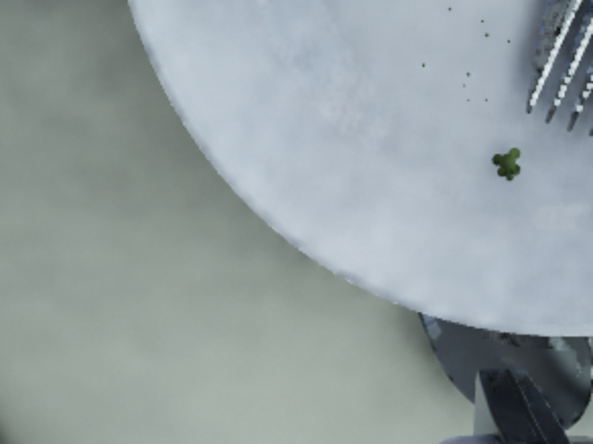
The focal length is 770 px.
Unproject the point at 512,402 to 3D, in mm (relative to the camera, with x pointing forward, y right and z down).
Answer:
(144, 42, 35)

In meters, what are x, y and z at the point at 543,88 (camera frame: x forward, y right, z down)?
(0.189, 0.061, -0.033)

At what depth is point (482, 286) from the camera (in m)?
0.17

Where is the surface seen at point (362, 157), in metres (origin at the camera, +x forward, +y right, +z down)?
(0.191, 0.017, -0.016)

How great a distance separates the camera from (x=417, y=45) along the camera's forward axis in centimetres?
19.5

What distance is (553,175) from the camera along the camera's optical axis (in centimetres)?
18.7

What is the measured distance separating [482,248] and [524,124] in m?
0.03

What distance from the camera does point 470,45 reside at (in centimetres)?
19.2

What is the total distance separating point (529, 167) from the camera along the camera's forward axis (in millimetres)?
189

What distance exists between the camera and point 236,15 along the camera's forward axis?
0.610ft

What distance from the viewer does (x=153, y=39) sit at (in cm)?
16.7

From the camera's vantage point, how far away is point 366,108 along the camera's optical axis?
0.640 feet

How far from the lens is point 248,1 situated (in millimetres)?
188
